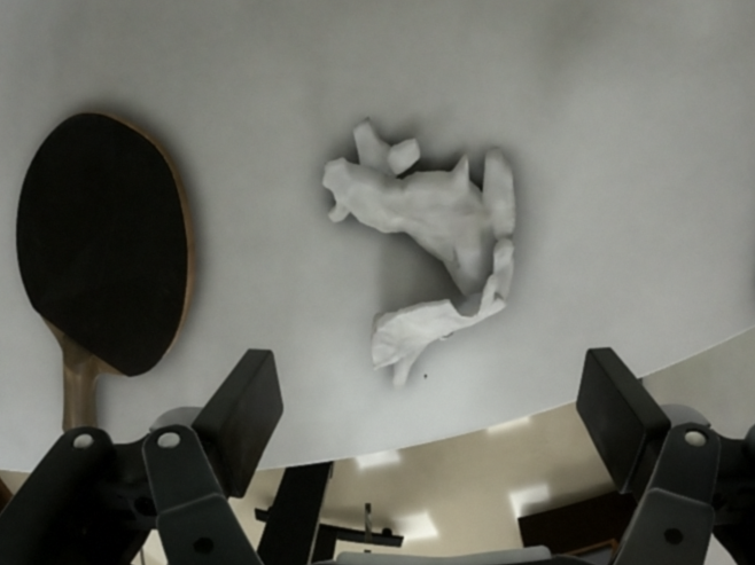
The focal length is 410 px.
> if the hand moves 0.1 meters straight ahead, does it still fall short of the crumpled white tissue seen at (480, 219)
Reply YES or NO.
NO.
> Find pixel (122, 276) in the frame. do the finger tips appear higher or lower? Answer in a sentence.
In the frame, the finger tips appear lower than pixel (122, 276).
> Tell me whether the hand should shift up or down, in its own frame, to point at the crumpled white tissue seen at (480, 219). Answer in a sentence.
In the end effector's frame, the vertical direction toward the crumpled white tissue seen at (480, 219) is up.
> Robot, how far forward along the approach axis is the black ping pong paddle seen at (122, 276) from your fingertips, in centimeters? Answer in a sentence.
Looking down the gripper's axis, the fingertips are behind the black ping pong paddle seen at (122, 276) by 7.5 centimeters.
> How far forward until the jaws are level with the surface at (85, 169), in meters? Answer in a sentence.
The surface at (85, 169) lies ahead of the gripper tips, along the gripper axis, by 0.076 meters.
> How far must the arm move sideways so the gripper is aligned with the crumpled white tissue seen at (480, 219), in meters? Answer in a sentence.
The off-center distance of the crumpled white tissue seen at (480, 219) from the gripper centerline is 0.023 meters to the right.
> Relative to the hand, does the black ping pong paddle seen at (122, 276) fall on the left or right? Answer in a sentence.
In the photo, the black ping pong paddle seen at (122, 276) is found to the left of the gripper.
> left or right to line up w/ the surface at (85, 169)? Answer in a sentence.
From the hand's current position, the surface at (85, 169) is to the left.
